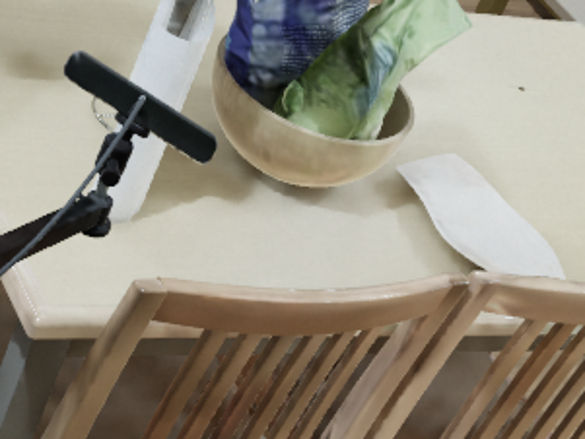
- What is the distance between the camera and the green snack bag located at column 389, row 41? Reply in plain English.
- As far as I can tell, the green snack bag located at column 389, row 41 is 2.67 meters from the camera.
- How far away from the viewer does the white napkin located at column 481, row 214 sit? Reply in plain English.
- The distance between the lens and the white napkin located at column 481, row 214 is 2.82 meters.
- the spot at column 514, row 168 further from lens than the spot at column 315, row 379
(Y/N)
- Y
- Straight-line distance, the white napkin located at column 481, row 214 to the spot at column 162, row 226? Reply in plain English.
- The segment joining the white napkin located at column 481, row 214 and the spot at column 162, row 226 has a length of 0.49 meters.
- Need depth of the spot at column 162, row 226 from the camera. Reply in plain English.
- Seen from the camera, the spot at column 162, row 226 lies at a depth of 2.56 meters.
